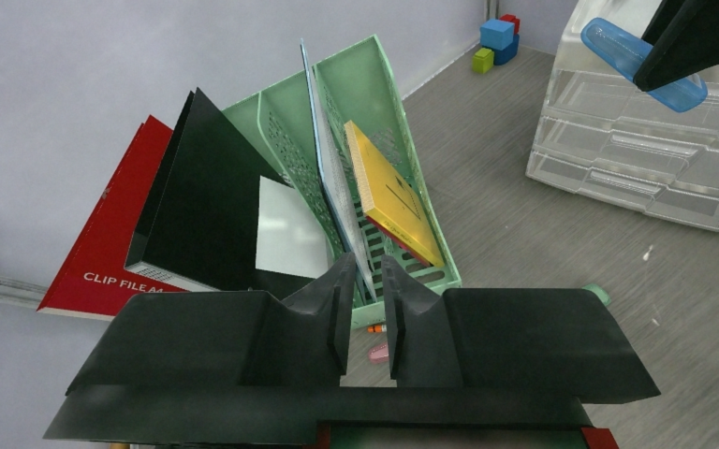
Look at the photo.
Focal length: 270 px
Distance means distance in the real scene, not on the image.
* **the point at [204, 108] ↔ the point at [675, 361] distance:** 60 centimetres
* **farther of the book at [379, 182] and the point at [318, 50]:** the point at [318, 50]
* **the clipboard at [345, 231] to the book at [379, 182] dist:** 12 centimetres
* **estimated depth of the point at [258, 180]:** 38 centimetres
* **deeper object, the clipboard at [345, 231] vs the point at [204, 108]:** the point at [204, 108]
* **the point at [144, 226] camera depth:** 22 centimetres
